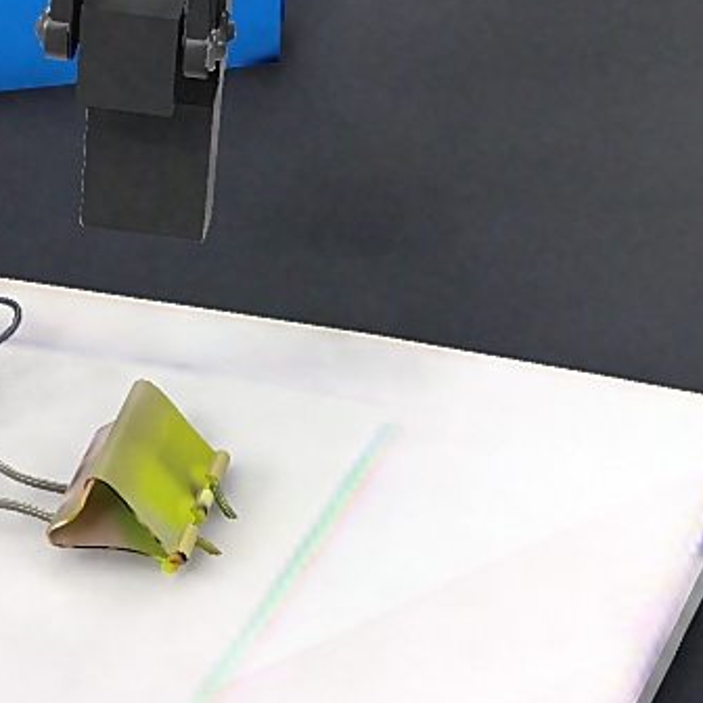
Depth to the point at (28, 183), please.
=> Approximately 541 millimeters.
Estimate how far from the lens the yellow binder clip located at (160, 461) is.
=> Maybe 434 millimeters.
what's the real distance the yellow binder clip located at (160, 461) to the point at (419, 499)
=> Around 37 millimeters, point to point.
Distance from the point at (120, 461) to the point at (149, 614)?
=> I'd say 21 millimeters.
